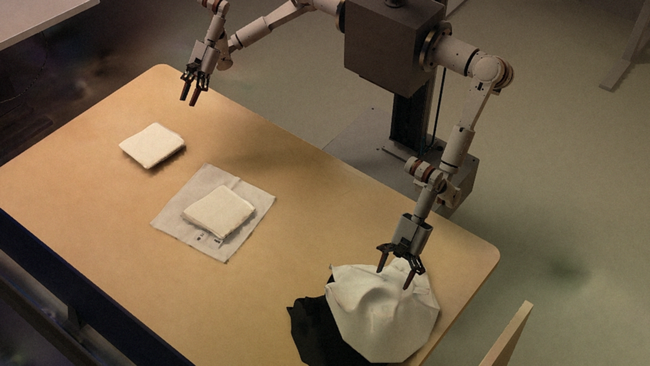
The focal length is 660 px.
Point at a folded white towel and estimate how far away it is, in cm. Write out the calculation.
Location: (137, 147)
Opposite edges: (133, 157), (168, 132)
Size in the image = √((168 − 133)² + (157 − 132)²) = 43 px
Real size ≈ 15.6 cm
Distance from the camera = focal length × real size / size in the image = 660 × 15.6 / 43 = 239.4 cm
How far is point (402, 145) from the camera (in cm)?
274.7
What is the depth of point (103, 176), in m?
2.225
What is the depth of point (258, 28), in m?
2.375
